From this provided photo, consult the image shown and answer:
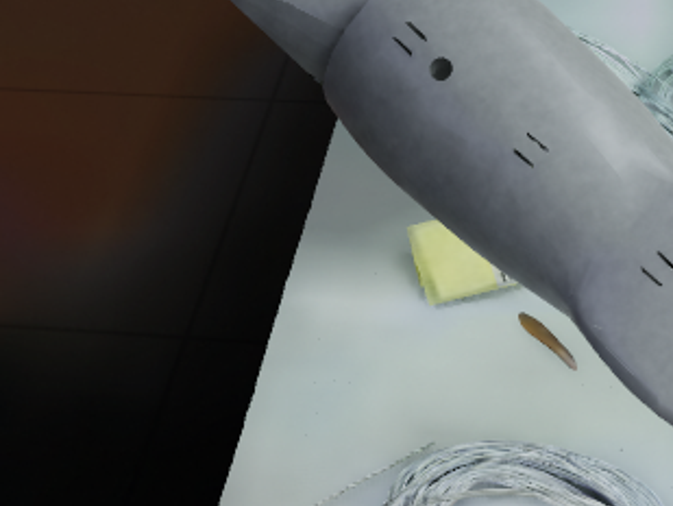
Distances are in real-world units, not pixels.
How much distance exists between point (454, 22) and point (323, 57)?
0.236 ft

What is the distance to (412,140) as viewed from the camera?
32.59 inches

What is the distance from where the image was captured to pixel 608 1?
5.736 ft

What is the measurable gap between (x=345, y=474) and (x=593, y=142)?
1.692 ft

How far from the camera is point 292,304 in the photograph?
1.42 meters

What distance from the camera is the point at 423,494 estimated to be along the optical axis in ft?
4.05

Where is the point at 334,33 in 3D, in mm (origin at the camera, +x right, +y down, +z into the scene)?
(-1, -99, 854)

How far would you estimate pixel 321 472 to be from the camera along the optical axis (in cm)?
126.9

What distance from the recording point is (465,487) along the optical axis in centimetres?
124.3

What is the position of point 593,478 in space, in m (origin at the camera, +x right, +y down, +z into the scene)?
(0.170, 0.149, 1.232)

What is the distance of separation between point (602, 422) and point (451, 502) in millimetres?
132

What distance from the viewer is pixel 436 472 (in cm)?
124.7

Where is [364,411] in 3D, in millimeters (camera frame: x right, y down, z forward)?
(20, 111, 1316)

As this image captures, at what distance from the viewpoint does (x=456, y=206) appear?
82.7 centimetres

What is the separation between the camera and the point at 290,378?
1349 millimetres
